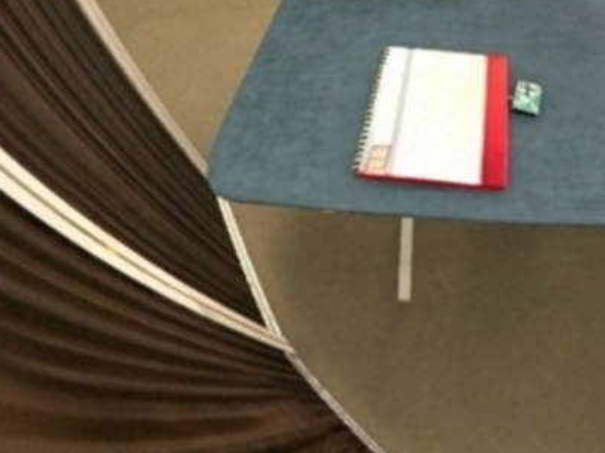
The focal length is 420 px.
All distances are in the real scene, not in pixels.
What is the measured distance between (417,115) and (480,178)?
12.0 centimetres

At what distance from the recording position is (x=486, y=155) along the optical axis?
45.6 centimetres

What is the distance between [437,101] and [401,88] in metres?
0.054

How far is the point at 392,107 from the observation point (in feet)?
1.691

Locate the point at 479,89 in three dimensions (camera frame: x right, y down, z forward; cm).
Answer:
(23.3, -18.0, 49.6)

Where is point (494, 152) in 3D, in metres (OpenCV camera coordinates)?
(0.229, -0.085, 0.455)

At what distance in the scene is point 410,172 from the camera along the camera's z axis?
47.3 centimetres

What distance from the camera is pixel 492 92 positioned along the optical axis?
48.9cm

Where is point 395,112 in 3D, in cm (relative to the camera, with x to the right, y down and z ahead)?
(11.8, -14.7, 51.1)

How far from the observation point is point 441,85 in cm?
51.2

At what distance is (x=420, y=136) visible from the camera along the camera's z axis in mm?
488

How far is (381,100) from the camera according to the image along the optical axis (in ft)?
1.719

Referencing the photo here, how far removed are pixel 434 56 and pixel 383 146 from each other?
173 mm

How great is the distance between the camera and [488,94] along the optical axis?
1.606ft

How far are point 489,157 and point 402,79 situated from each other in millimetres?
169

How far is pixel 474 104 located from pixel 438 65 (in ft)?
0.282

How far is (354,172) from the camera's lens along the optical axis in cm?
50.2

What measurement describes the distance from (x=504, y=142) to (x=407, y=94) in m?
0.147
